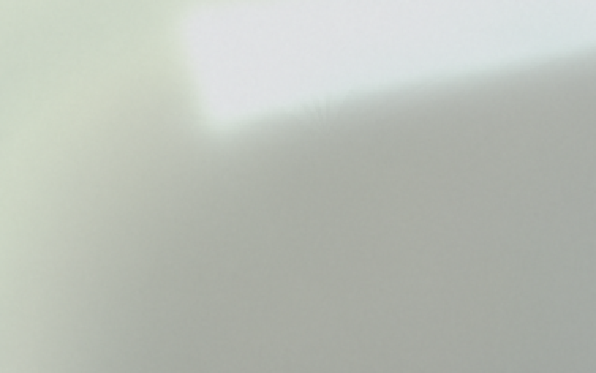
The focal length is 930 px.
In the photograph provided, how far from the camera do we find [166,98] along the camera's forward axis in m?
0.041

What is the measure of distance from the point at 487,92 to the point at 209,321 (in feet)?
0.051

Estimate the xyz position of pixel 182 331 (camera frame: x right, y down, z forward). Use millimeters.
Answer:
(-5, 6, 40)

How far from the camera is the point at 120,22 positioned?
42 millimetres

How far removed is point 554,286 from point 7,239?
0.077ft

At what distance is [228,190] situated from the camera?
40 millimetres

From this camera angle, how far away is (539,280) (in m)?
0.040

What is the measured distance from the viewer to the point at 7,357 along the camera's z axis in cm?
3.9

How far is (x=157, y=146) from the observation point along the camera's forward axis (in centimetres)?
4.1

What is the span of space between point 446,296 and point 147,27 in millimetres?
18

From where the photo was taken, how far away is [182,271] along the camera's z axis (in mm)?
40

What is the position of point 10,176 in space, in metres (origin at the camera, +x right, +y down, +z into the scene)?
(-0.013, 0.000, 0.040)

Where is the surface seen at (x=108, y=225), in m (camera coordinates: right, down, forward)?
(-0.008, 0.002, 0.040)

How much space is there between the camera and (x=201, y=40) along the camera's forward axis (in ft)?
0.136

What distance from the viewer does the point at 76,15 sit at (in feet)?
0.137
